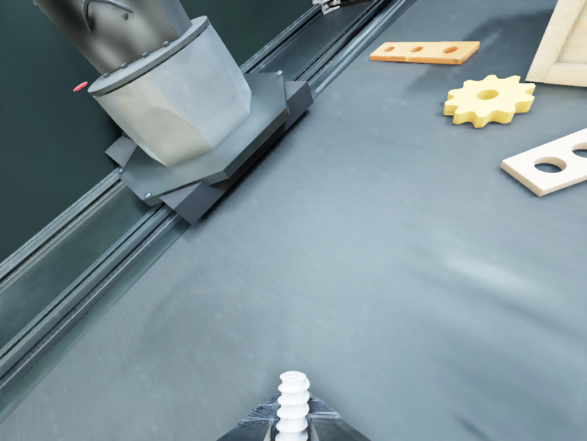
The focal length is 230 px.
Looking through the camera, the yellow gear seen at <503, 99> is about one hundred sixty-five millimetres away.
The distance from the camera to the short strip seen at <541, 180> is one hundred twenty-seven millimetres.
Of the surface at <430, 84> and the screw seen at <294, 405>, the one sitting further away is the surface at <430, 84>.
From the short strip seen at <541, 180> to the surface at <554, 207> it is sixteen millimetres.
